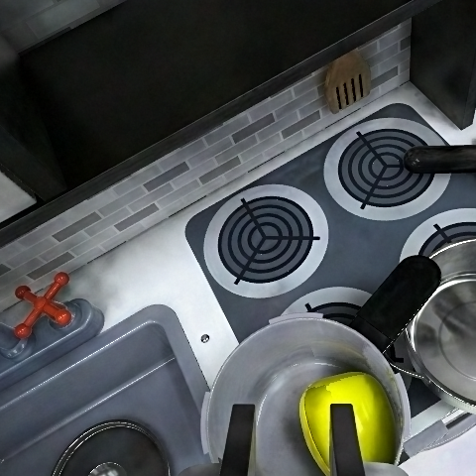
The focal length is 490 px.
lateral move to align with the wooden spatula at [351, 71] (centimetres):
right by 5.6
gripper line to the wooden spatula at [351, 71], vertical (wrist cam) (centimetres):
up by 15.3
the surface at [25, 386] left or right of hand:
left
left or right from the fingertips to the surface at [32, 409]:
left
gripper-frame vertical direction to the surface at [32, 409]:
down
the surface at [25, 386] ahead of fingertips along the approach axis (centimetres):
25.1
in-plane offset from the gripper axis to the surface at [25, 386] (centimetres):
left by 23.1 / down by 11.8
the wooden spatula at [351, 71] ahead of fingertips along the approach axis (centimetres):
31.4
